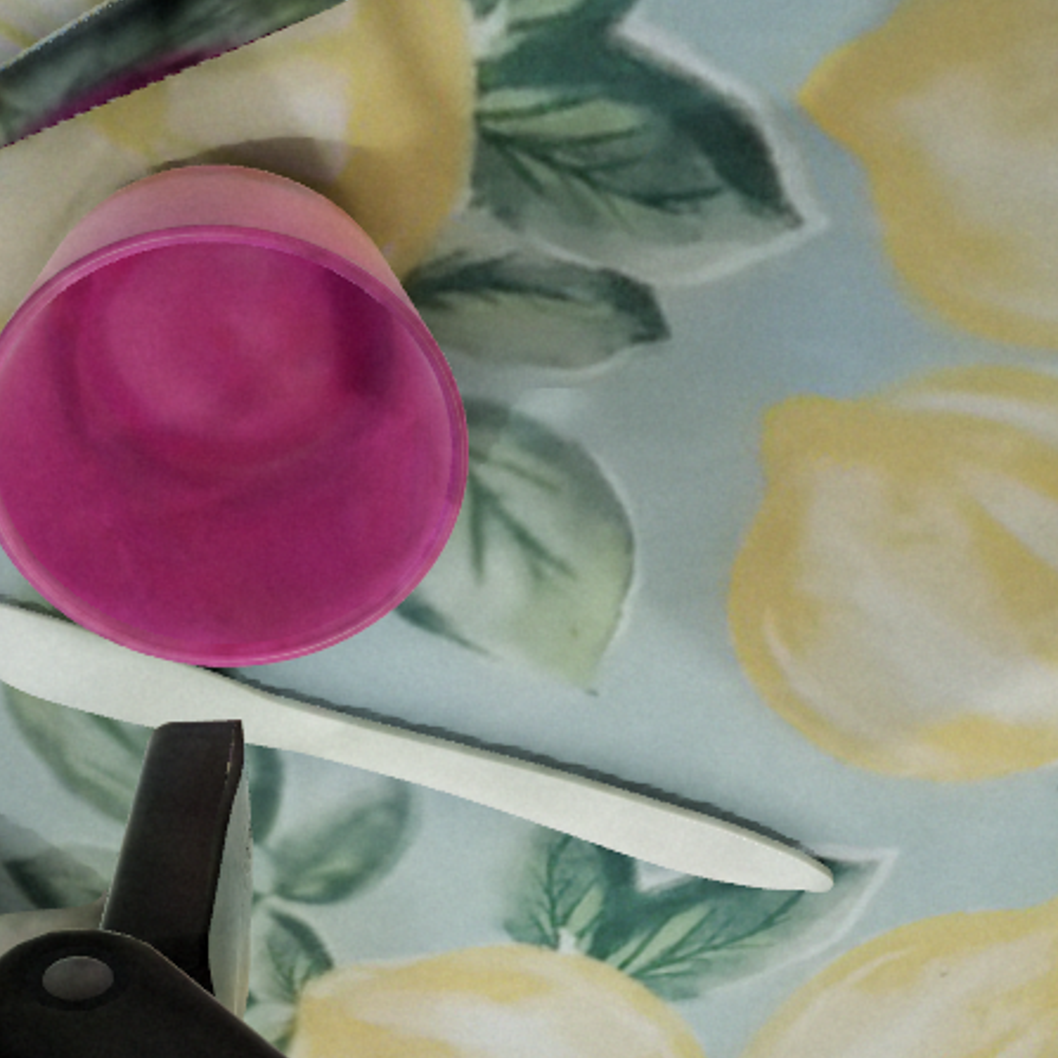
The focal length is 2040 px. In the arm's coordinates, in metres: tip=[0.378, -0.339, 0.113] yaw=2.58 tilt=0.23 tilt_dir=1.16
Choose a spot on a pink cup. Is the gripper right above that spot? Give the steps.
Pink cup: at (308, 457)
Where the gripper would land: (554, 210)
Gap right in the image ≈ -0.032 m
Gap up in the image ≈ -0.033 m
Image right, in the arm's axes = (cos(yaw), sin(yaw)) = (cos(2.58), sin(2.58)) = (-0.846, 0.533)
Image up, in the arm's axes = (-sin(yaw), cos(yaw)) = (-0.533, -0.846)
Move = gap right × image right + gap up × image up = -0.032 × (-0.846, 0.533) + (-0.033) × (-0.533, -0.846) = (0.045, 0.011) m
Goal = tip + move = (0.378, -0.339) + (0.045, 0.011) = (0.423, -0.328) m
Length of the move = √(0.045² + 0.011²) = 0.046 m
Lined up (within 0.02 m)? 0.046 ≥ 0.02, so no
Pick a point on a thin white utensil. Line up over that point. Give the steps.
Thin white utensil: at (62, 661)
Where the gripper would land: (554, 210)
Gap right in the image ≈ -0.069 m
Gap up in the image ≈ -0.067 m
Image right, in the arm's axes = (cos(yaw), sin(yaw)) = (cos(2.58), sin(2.58)) = (-0.846, 0.533)
Image up, in the arm's axes = (-sin(yaw), cos(yaw)) = (-0.533, -0.846)
Move = gap right × image right + gap up × image up = -0.069 × (-0.846, 0.533) + (-0.067) × (-0.533, -0.846) = (0.094, 0.020) m
Goal = tip + move = (0.378, -0.339) + (0.094, 0.020) = (0.472, -0.319) m
Length of the move = √(0.094² + 0.020²) = 0.096 m
Lined up before moving (within 0.02 m)? 0.096 ≥ 0.02, so no
